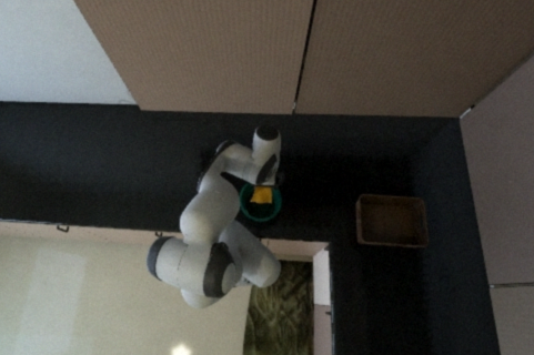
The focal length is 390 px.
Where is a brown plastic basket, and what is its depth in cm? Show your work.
Pixel: (382, 212)
Opposite edges: (390, 246), (393, 196)
Span in the image = sqrt((393 - 390)^2 + (246 - 196)^2) = 50 px
Real span ≈ 19.3 cm
Depth = focal length * real span / span in the image = 390 * 19.3 / 50 = 150.5 cm
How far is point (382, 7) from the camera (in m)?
0.704
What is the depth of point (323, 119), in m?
1.736
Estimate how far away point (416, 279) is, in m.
1.456
